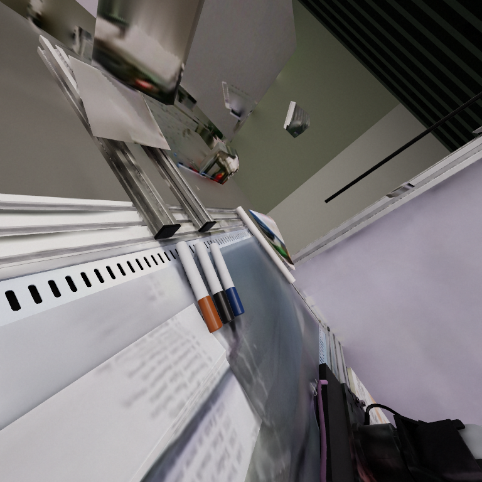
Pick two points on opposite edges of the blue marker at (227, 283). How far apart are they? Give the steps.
Real span ≈ 14.1 cm
Opposite edges: (211, 243), (240, 314)
Apparent span = √((240 − 211)² + (314 − 243)²) = 77 px
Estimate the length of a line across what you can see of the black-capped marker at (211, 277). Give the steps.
Real span ≈ 13.9 cm
Opposite edges: (197, 242), (229, 321)
Apparent span = √((229 − 197)² + (321 − 242)²) = 85 px
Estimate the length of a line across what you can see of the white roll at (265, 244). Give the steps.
Real span ≈ 30.6 cm
Opposite edges: (237, 207), (293, 282)
Apparent span = √((293 − 237)² + (282 − 207)²) = 94 px
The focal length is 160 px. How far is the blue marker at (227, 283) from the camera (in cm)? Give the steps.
Distance from the camera = focal length × real span ÷ apparent span = 160 × 14.1 ÷ 77 = 29.3 cm
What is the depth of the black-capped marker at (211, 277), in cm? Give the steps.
Distance from the camera = focal length × real span ÷ apparent span = 160 × 13.9 ÷ 85 = 26.2 cm
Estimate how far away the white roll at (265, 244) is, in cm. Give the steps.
Distance from the camera = focal length × real span ÷ apparent span = 160 × 30.6 ÷ 94 = 52.1 cm
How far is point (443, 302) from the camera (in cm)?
43.2
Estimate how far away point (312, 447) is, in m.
0.232
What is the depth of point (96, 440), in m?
0.109
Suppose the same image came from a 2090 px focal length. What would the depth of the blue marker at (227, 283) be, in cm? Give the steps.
Distance from the camera = focal length × real span ÷ apparent span = 2090 × 14.1 ÷ 77 = 382.7 cm
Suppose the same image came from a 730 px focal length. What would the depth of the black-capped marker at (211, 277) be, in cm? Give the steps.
Distance from the camera = focal length × real span ÷ apparent span = 730 × 13.9 ÷ 85 = 119.4 cm
